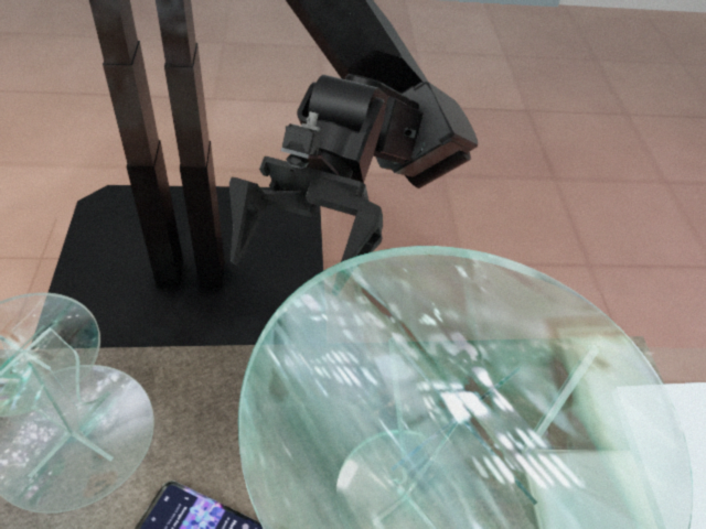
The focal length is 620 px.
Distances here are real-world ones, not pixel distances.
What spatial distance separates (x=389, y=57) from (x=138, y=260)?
86.6cm

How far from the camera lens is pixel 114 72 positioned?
0.985 m

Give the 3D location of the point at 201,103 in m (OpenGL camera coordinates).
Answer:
(-0.263, 0.281, -1.080)

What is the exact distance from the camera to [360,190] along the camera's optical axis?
56.7cm

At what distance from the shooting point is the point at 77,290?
1.367 metres

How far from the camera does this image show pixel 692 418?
0.432 meters

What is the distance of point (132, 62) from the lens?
98.5 cm

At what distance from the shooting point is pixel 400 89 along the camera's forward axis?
870 mm

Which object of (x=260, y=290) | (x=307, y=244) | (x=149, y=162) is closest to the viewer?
(x=149, y=162)

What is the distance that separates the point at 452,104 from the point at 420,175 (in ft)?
0.355

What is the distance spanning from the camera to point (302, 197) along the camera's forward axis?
0.619 m

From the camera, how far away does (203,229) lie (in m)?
1.260

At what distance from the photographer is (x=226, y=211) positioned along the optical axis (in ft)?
5.136

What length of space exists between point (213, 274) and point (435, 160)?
0.693 m

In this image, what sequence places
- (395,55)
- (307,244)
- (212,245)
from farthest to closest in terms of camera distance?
1. (307,244)
2. (212,245)
3. (395,55)

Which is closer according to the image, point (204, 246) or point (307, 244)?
point (204, 246)

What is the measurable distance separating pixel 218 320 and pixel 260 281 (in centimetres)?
13.8

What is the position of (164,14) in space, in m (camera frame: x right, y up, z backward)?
(-0.279, 0.371, -0.923)

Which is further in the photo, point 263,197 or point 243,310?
point 243,310

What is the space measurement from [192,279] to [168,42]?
596 mm

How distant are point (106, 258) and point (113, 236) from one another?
0.070m

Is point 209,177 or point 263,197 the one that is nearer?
point 263,197

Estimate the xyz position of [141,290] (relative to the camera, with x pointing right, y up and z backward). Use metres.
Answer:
(-0.469, -0.058, -1.381)
